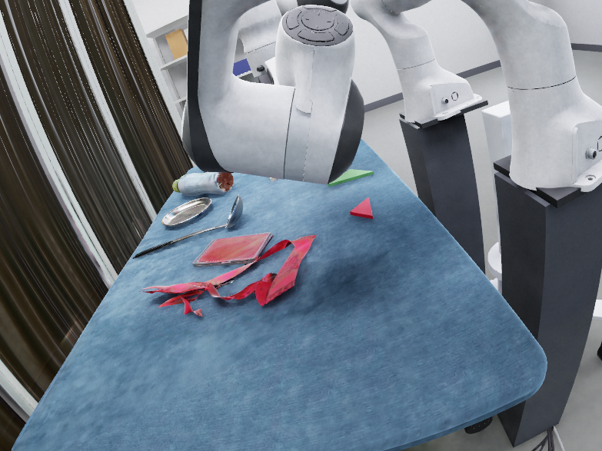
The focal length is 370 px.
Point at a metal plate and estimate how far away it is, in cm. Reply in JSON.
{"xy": [184, 214], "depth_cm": 91.1}
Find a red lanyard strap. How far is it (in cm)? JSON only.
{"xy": [267, 284], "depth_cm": 47.8}
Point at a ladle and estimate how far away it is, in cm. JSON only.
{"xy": [234, 218], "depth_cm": 69.9}
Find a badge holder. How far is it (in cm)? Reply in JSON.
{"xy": [217, 249], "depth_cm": 63.6}
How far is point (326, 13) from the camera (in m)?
0.333
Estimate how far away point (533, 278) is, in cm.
44.5
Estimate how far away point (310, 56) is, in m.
0.321
